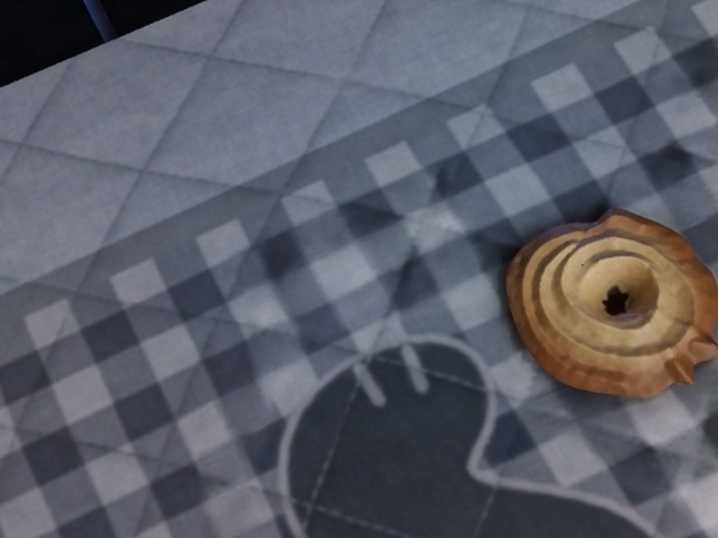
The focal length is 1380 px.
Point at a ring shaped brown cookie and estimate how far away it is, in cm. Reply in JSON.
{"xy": [600, 300], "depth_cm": 29.3}
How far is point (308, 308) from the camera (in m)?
0.301
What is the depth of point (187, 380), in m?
0.296
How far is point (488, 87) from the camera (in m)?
0.322
